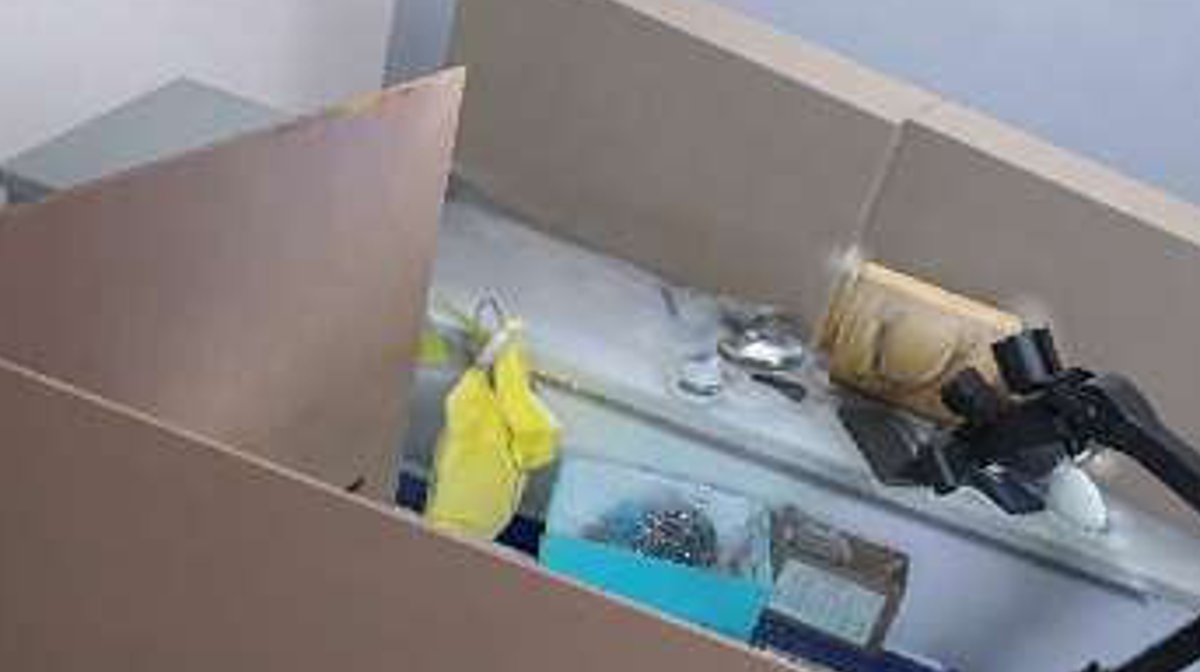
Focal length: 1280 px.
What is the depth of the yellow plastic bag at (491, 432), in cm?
158.3
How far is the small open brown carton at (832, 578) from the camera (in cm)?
163.0
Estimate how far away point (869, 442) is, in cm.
164.7
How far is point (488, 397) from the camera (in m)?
1.533
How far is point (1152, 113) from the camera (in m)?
2.644
